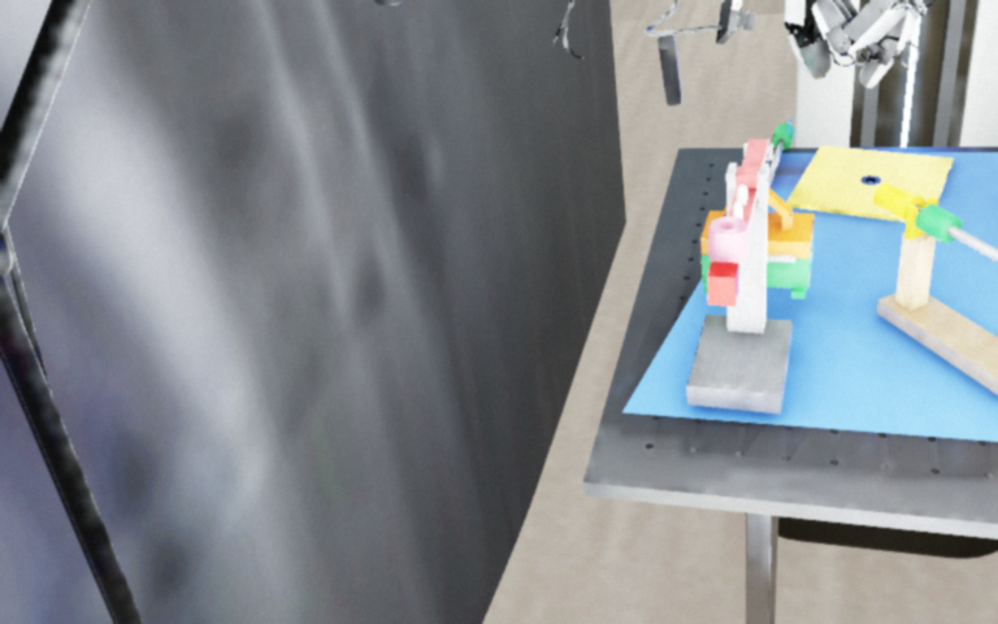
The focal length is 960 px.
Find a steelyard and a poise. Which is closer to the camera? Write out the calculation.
Steelyard: pixel (746, 380), depth: about 67.0 cm
Poise: pixel (733, 234), depth: about 56.2 cm
Depths: 56.2 < 67.0
Closer: poise
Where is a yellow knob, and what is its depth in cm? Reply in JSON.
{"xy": [897, 208], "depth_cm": 69.1}
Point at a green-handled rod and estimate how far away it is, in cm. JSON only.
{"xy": [784, 137], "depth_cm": 97.9}
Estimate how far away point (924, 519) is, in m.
0.58
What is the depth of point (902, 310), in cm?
71.9
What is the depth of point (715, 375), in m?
0.68
